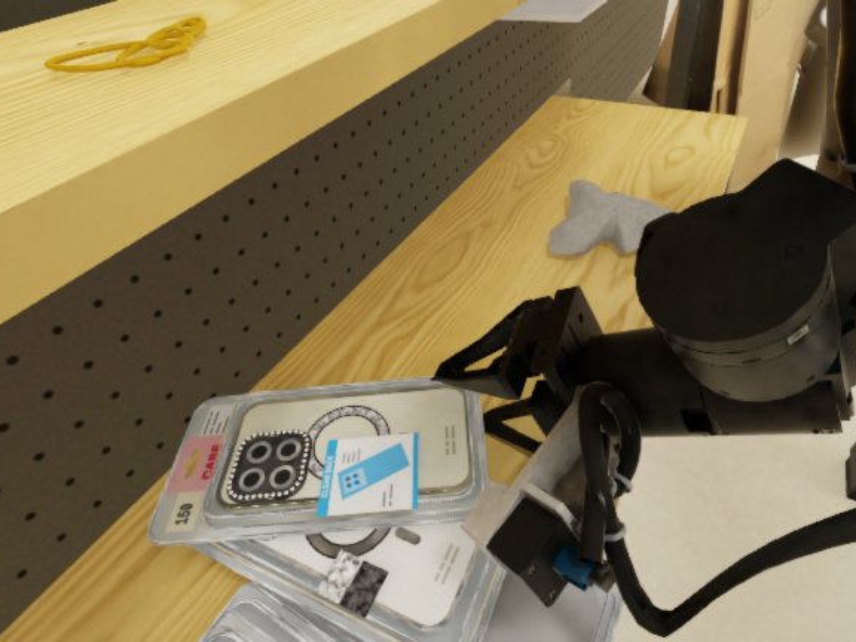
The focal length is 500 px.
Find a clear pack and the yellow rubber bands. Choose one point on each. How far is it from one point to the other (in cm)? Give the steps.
Clear pack: at (286, 489), depth ≈ 29.2 cm
Yellow rubber bands: at (162, 42), depth ≈ 14.6 cm
Difference in the image plane ≈ 18.1 cm
Depth difference = 29.2 − 14.6 = 14.6 cm
Total distance = √(difference in the image plane² + depth difference²) = √(18.1² + 14.6²) = 23.3 cm
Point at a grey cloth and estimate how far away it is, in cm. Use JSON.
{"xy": [580, 229], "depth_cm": 49.3}
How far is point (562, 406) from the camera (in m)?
0.253
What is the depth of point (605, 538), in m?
0.206
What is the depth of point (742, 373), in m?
0.171
